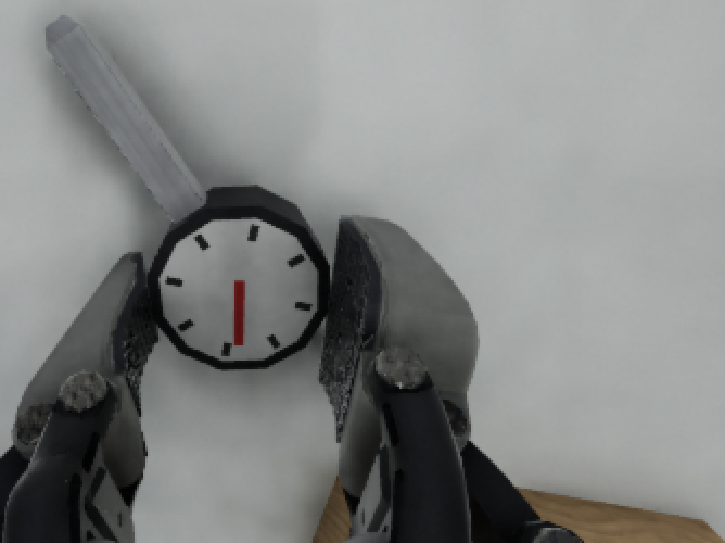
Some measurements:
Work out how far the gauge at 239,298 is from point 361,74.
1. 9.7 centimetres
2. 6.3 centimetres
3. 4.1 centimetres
2
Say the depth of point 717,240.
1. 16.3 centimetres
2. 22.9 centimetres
1
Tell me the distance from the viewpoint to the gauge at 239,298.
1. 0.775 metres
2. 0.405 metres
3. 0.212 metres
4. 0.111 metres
4
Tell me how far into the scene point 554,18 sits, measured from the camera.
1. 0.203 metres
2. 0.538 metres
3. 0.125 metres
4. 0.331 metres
3
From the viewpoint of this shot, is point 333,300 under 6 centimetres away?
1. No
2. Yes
1
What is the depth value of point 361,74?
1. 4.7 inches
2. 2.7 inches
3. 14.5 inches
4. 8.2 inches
1
